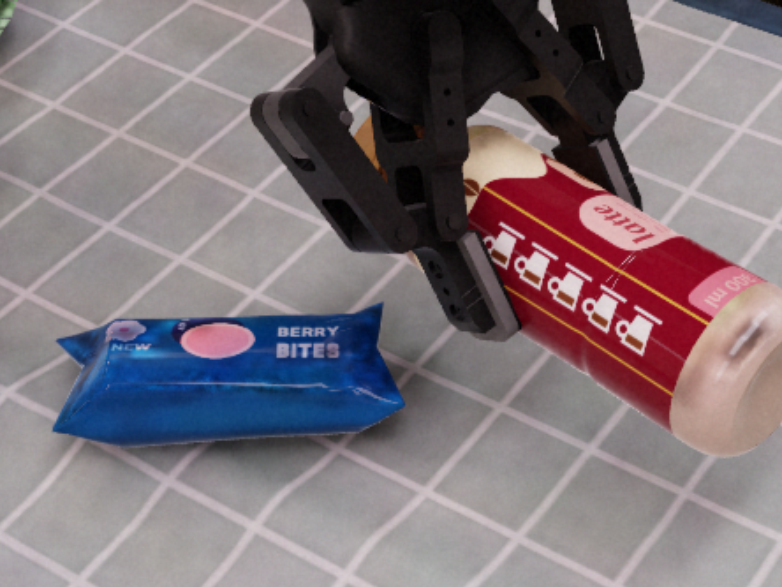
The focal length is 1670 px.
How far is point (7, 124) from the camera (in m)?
0.725
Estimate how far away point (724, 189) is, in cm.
68.7
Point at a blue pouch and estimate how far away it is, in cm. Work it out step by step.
Location: (273, 393)
Endpoints: (72, 387), (387, 366)
Apparent size = √((387 - 72)² + (387 - 366)²) = 316 px
Real size ≈ 10.8 cm
Distance = focal length · real size / apparent size = 1670 · 10.8 / 316 = 57.1 cm
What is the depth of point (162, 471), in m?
0.579
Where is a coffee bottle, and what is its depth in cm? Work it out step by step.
Location: (661, 356)
Endpoints: (573, 366), (657, 220)
Apparent size = √((657 - 573)² + (366 - 220)²) = 168 px
Real size ≈ 5.3 cm
Distance = focal length · real size / apparent size = 1670 · 5.3 / 168 = 52.7 cm
